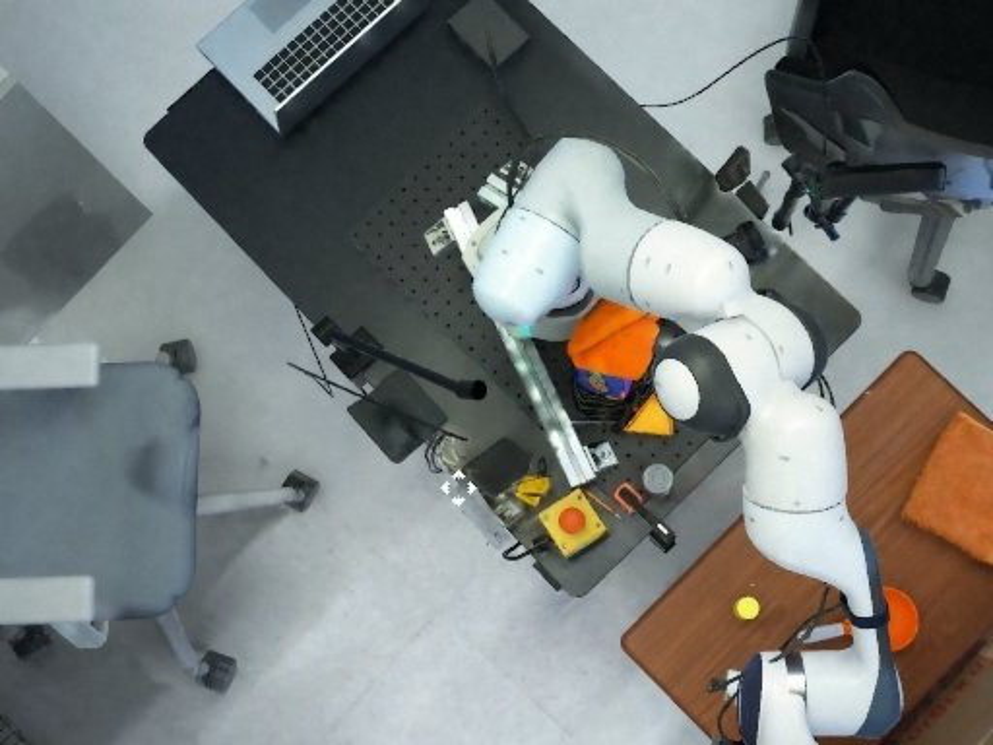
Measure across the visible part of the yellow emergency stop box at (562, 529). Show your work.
Physical span ≈ 10.2 cm
Opposite edges: (535, 548), (593, 509)
Span in pixels = √((593 − 535)² + (548 − 509)²) = 70 px
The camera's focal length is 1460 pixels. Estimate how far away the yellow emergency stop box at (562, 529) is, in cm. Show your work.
Distance = focal length × physical span ÷ span in pixels = 1460 × 10.2 ÷ 70 = 212.7 cm
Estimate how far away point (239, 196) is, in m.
2.27
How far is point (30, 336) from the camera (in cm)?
295.7
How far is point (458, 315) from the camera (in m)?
2.20
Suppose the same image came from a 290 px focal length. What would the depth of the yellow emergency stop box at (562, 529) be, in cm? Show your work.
Distance = focal length × physical span ÷ span in pixels = 290 × 10.2 ÷ 70 = 42.3 cm
